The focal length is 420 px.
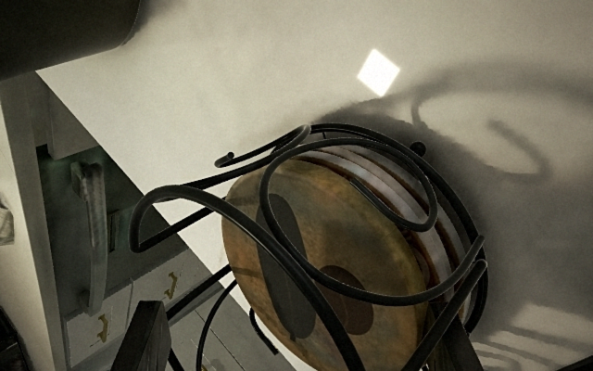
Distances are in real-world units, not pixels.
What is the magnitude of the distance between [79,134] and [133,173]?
368mm

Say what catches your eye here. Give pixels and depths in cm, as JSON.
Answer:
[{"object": "wire coaster basket", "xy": [277, 249], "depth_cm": 9.7}]

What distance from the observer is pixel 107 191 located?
810 mm

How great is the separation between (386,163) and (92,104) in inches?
10.42

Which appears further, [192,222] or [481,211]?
[192,222]

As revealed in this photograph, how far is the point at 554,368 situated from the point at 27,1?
0.257 meters

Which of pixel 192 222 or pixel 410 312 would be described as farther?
pixel 192 222

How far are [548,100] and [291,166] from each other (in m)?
0.082

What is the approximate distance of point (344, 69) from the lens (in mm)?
162

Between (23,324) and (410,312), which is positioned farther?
(23,324)

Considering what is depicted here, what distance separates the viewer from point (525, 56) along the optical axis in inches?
4.74

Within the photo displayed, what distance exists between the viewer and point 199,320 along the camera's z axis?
1.659m

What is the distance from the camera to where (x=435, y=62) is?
138 mm

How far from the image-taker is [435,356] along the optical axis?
127mm

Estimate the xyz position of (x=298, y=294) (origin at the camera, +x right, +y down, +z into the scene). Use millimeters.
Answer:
(1, 45, 173)

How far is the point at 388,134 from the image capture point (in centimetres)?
16.1

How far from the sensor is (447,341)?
121 mm

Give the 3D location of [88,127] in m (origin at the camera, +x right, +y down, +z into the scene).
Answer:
(-0.172, -0.048, 0.347)
